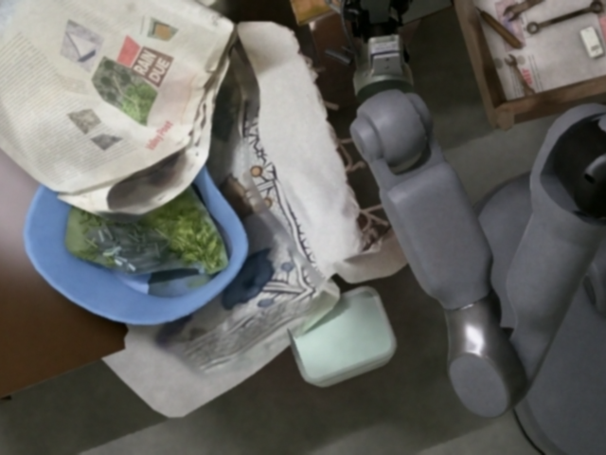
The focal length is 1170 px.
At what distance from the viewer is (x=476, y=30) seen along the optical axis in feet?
6.19

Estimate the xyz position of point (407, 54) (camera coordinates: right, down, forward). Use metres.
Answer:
(0.137, -0.226, 1.536)

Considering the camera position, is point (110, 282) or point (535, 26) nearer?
point (535, 26)

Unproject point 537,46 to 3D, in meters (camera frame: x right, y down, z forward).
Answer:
(0.388, -0.299, 1.947)

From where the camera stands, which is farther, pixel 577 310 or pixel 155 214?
pixel 577 310

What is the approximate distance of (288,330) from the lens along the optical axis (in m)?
2.04

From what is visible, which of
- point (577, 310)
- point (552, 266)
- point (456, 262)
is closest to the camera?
point (552, 266)

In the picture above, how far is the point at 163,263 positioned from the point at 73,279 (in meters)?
0.16

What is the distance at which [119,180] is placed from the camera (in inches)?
80.78

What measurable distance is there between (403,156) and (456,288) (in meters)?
0.18

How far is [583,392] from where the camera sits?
219.8 cm

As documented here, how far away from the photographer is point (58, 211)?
6.833 ft

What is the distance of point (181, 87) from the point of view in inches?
78.00

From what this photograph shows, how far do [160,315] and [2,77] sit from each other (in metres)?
0.49

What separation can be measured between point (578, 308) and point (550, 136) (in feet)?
3.01

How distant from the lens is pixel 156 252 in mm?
2074

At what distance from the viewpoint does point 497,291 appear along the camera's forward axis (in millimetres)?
2242
